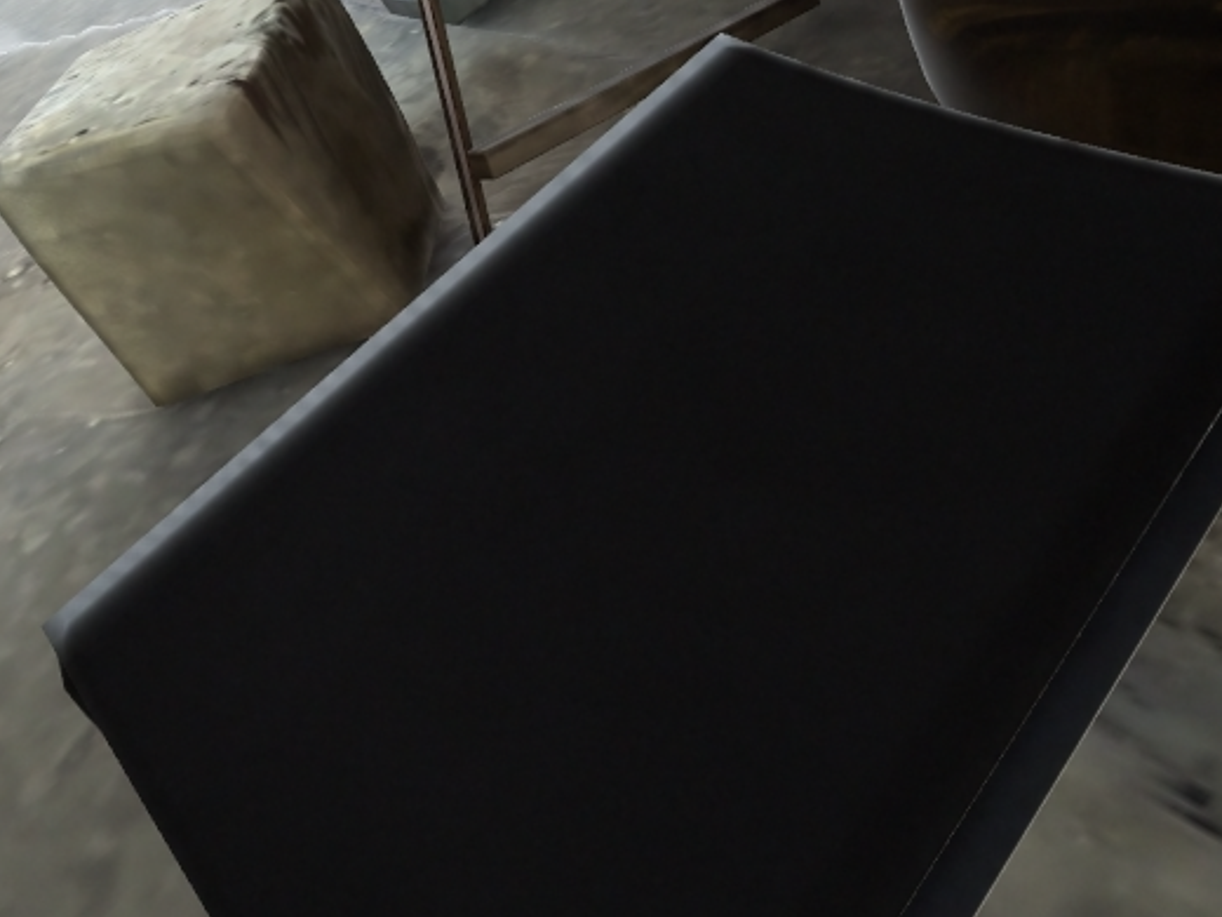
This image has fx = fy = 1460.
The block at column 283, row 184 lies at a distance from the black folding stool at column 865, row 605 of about fifty-four centimetres.
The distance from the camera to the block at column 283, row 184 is seventy-three centimetres.
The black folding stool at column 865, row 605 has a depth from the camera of twenty-seven centimetres.
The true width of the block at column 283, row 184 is twenty-one centimetres.
